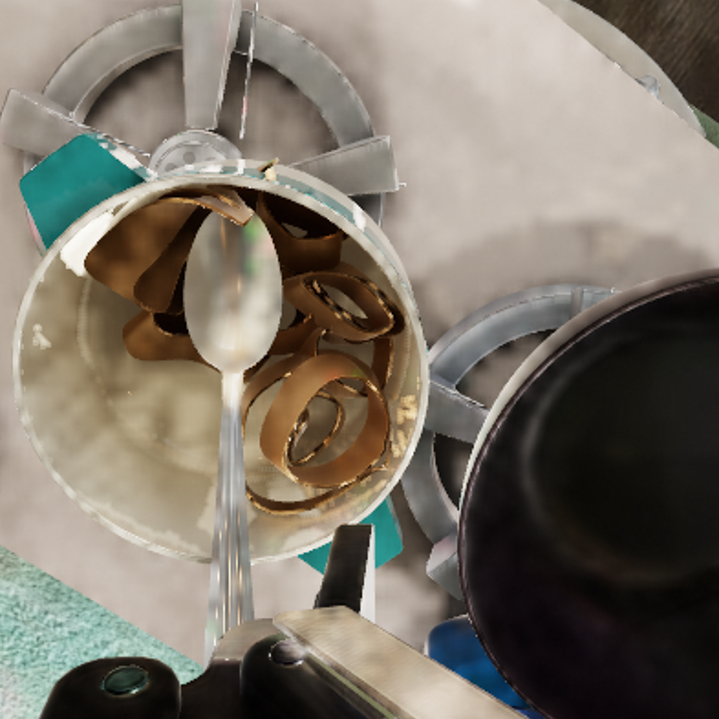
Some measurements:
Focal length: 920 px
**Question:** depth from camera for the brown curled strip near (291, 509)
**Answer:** 30.8 cm

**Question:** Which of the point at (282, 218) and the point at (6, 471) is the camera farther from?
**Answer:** The point at (6, 471)

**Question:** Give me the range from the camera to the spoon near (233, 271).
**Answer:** 29.7 cm

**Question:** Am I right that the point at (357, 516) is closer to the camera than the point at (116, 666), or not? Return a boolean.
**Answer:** False

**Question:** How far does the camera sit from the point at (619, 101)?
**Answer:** 33.2 cm

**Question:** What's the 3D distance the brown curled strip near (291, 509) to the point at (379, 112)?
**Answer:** 14.5 cm

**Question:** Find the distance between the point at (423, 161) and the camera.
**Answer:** 34.0 cm

